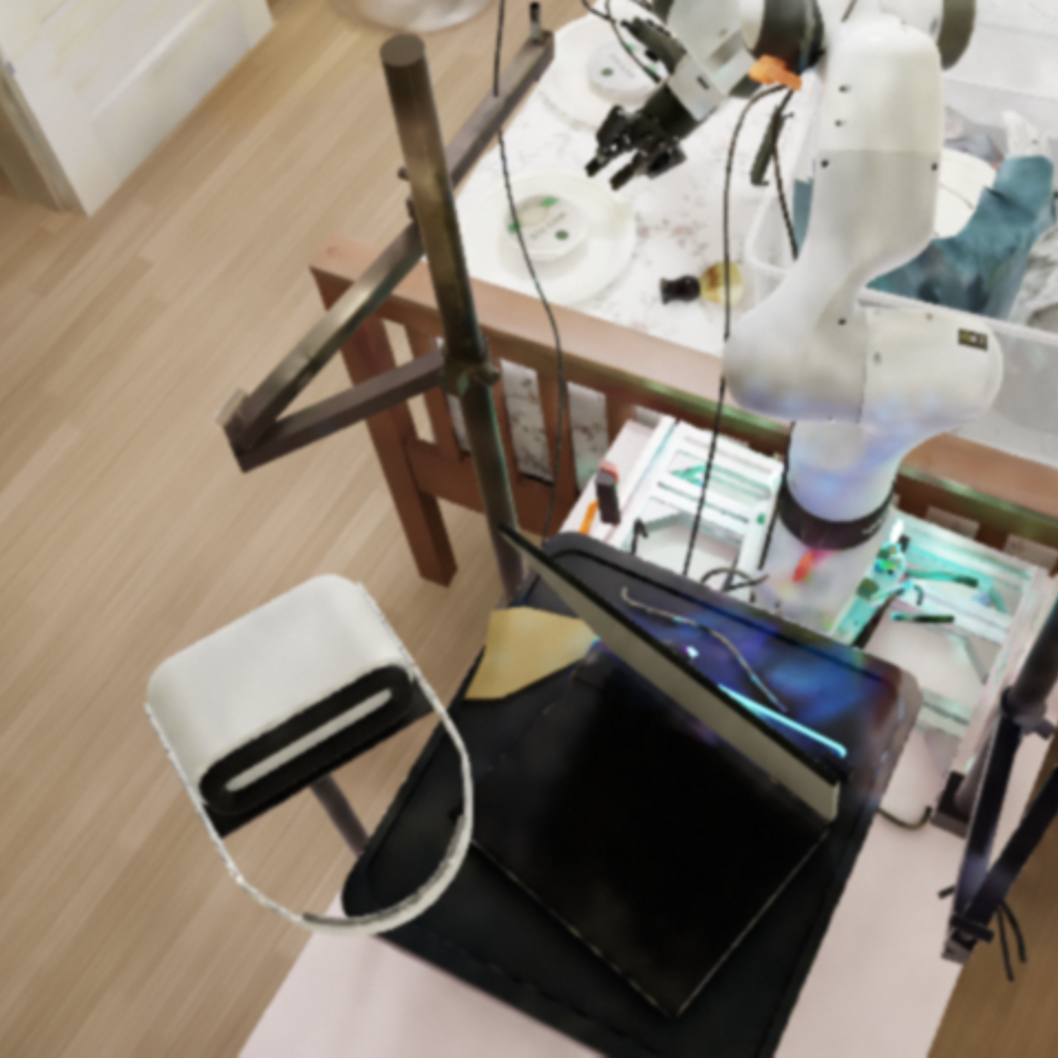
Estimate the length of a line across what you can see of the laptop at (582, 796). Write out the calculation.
Real span: about 26.0 cm
Edges: (522, 887), (683, 647)
Span in pixels = sqrt((683 - 522)^2 + (887 - 647)^2) = 289 px
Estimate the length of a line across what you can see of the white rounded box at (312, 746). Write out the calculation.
Real span: about 25.7 cm
Edges: (241, 618), (409, 920)
Span in pixels = sqrt((409 - 241)^2 + (920 - 618)^2) = 346 px
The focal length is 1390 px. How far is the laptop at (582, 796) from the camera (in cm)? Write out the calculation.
Depth = focal length * real span / span in pixels = 1390 * 26.0 / 289 = 125.1 cm
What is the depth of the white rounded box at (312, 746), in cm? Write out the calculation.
Depth = focal length * real span / span in pixels = 1390 * 25.7 / 346 = 103.2 cm
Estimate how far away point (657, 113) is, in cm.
179.5
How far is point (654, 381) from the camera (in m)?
1.69
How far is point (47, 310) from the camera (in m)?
3.01
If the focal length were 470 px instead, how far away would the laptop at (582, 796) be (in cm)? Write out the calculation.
Depth = focal length * real span / span in pixels = 470 * 26.0 / 289 = 42.3 cm
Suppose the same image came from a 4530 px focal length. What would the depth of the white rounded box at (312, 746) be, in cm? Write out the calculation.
Depth = focal length * real span / span in pixels = 4530 * 25.7 / 346 = 336.5 cm
